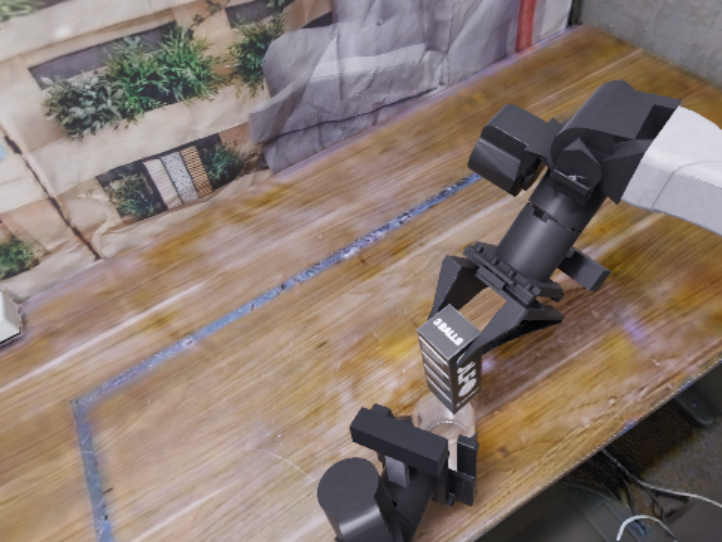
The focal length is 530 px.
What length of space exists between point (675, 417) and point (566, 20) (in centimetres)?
110.4

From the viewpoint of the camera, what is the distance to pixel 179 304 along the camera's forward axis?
901mm

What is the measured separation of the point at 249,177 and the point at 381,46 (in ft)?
1.164

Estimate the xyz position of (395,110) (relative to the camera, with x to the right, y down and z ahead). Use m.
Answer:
(0.073, -0.338, 1.116)

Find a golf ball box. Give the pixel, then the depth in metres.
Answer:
[451, 389], 0.520 metres

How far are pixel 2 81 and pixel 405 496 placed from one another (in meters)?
0.734

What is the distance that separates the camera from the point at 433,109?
1107 millimetres

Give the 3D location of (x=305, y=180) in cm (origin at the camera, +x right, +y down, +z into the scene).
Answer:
(-10.8, -17.7, 103.9)

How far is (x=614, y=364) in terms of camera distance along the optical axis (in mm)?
704

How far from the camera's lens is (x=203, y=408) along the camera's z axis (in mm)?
772

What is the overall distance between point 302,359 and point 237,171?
0.414 meters

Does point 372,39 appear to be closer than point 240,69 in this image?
No

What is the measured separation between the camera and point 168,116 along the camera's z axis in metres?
0.862

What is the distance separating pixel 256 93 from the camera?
2.964 feet

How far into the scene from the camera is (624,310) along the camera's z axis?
0.749m

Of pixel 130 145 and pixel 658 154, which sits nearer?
pixel 658 154

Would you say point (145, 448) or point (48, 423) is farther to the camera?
point (48, 423)

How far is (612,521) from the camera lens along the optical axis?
53.08 inches
